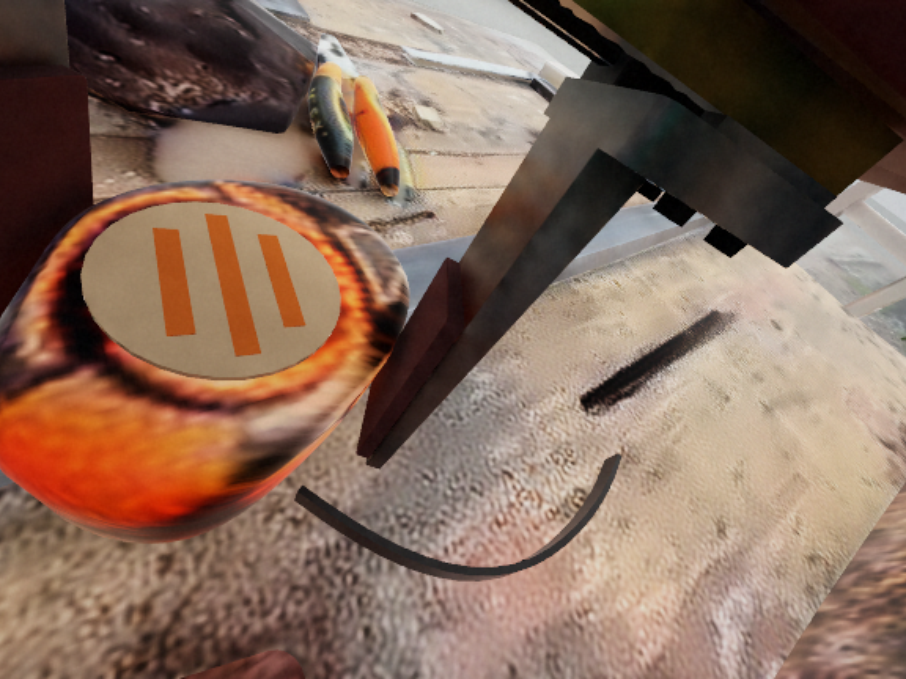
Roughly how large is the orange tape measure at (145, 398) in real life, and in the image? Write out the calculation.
True size ≈ 7.7 cm
Edges: (58, 515), (302, 190)
Size in the image = √((302 − 58)² + (515 − 190)²) = 406 px
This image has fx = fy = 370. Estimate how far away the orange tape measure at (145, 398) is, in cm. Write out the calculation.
Depth = focal length × true size / size in the image = 370 × 7.7 / 406 = 7.0 cm
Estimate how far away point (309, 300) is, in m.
0.074
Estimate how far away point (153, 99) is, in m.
0.206
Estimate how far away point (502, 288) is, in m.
0.053
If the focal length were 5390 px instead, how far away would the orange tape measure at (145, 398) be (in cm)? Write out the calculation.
Depth = focal length × true size / size in the image = 5390 × 7.7 / 406 = 102.2 cm
